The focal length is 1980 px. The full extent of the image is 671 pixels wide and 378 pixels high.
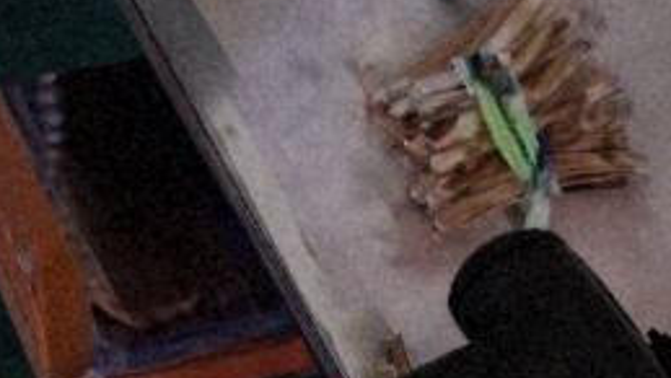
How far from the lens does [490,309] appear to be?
1083mm

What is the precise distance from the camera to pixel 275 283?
1.572 metres

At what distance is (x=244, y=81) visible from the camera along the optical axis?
1.696 metres

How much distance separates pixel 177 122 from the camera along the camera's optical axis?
193.0 centimetres

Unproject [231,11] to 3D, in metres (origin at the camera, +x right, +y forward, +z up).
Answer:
(-0.092, 1.759, 0.158)

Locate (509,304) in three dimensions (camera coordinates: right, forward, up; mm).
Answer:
(93, 1077, -62)

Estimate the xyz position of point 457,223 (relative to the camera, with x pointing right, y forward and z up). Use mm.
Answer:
(96, 1569, -27)

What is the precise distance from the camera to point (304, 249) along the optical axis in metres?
1.564

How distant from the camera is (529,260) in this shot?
108.6 centimetres

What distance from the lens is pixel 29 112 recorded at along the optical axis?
6.316ft

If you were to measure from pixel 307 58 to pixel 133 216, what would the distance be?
0.243 meters

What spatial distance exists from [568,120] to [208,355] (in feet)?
1.280

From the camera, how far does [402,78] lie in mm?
1697

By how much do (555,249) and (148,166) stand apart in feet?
2.770

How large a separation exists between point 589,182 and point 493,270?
0.559m

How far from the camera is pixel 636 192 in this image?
1644 millimetres
